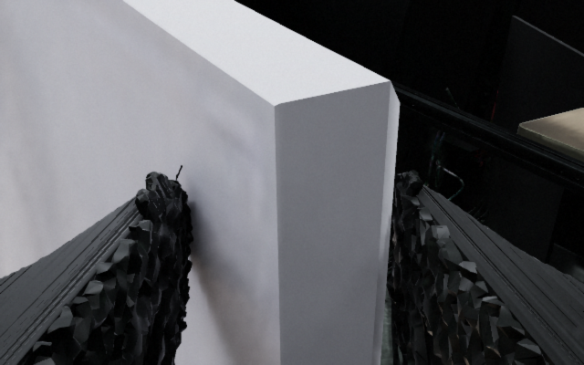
Out of the spot at pixel (111,73) and the spot at pixel (443,213), the one further from the camera is the spot at pixel (111,73).
The camera sees the spot at pixel (386,323) at a depth of one hundred ninety-one centimetres.
The camera is separated from the spot at pixel (26,98) by twenty-three centimetres.
The spot at pixel (252,163) is at a depth of eight centimetres.
The distance from the spot at pixel (443,213) to the spot at pixel (386,323) is one hundred eighty-seven centimetres.
Along the camera's viewing axis, the spot at pixel (305,204) is eight centimetres out.
From the lens, the spot at pixel (526,285) is about six centimetres away.
The spot at pixel (252,163) lies at a distance from the spot at pixel (111,73) of about six centimetres.
